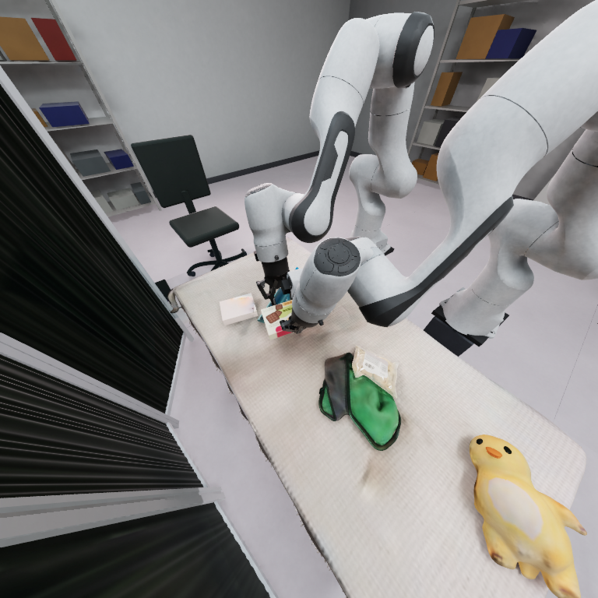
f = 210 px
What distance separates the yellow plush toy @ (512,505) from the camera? 14.5 inches
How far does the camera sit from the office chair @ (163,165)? 59.8 inches
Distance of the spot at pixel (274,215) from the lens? 19.6 inches
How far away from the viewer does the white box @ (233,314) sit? 28.9 inches
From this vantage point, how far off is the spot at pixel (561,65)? 8.2 inches
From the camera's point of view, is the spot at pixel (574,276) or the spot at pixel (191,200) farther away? the spot at pixel (191,200)
